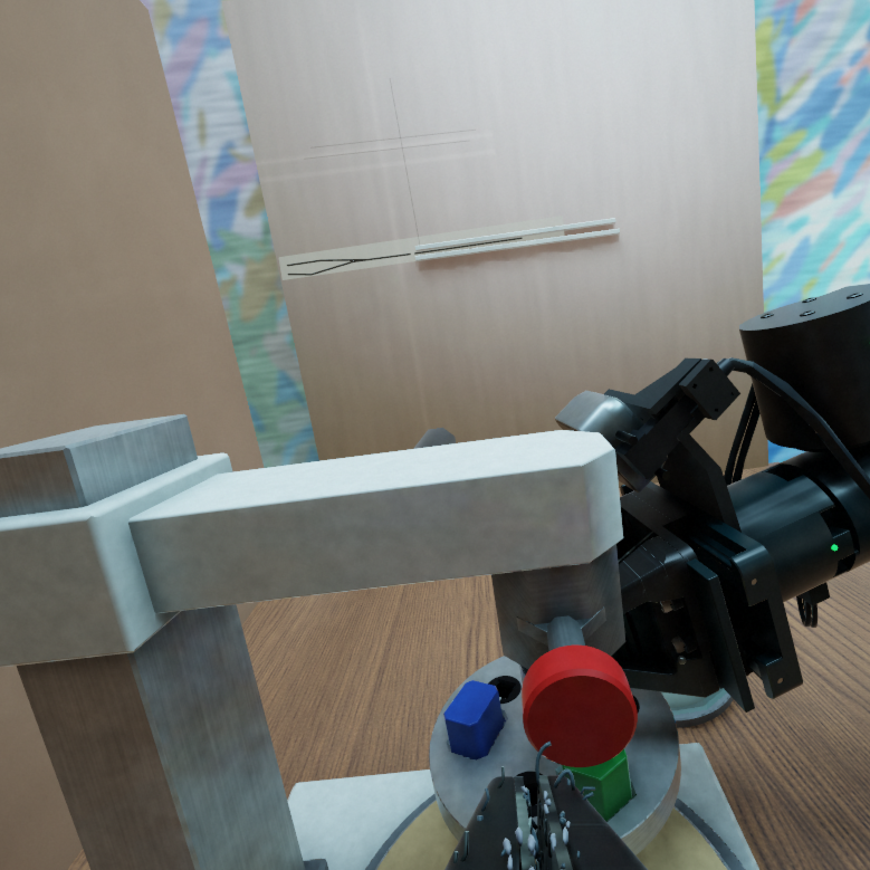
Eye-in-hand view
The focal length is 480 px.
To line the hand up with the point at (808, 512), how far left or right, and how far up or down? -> 0.131 metres right, then 0.015 metres up.
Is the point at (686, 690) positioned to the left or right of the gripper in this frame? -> Right.
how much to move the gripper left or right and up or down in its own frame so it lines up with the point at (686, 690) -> 0.074 metres right, then 0.057 metres down.
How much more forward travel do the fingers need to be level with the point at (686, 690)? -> Around 0.131 metres.
